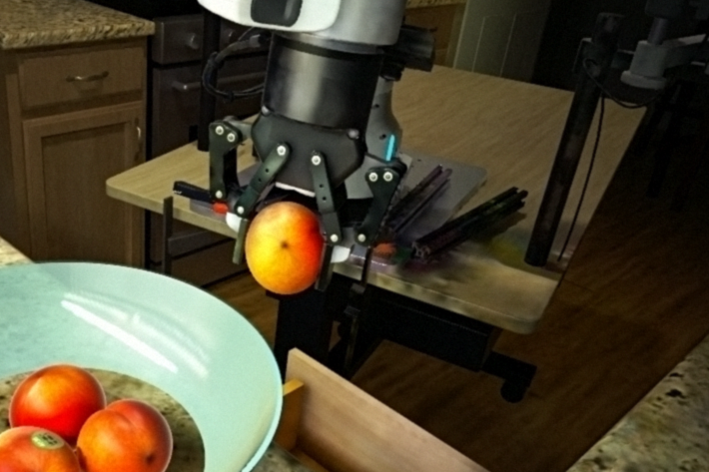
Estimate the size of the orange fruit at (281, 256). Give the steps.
Actual size ≈ 6.7 cm
Opposite edges: (274, 292), (293, 202)
Size in the image = √((293 − 274)² + (292 − 202)²) = 92 px
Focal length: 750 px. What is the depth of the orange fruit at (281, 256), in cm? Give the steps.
Depth = focal length × actual size ÷ size in the image = 750 × 6.7 ÷ 92 = 54.6 cm
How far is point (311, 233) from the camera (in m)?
0.541
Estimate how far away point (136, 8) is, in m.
2.077
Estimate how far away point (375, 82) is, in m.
0.493
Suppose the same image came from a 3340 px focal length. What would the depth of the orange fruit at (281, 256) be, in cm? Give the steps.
Depth = focal length × actual size ÷ size in the image = 3340 × 6.7 ÷ 92 = 243.2 cm
